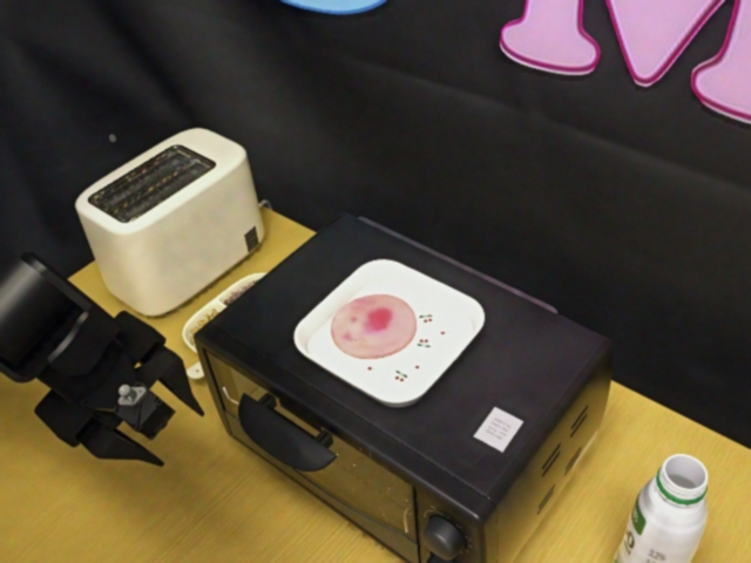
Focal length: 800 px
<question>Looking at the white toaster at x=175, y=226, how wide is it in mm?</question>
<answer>237 millimetres or so.</answer>
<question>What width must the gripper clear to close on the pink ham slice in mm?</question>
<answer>About 83 millimetres, judging by the image.</answer>
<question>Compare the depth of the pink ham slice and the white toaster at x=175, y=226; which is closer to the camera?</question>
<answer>The pink ham slice, it seems.</answer>
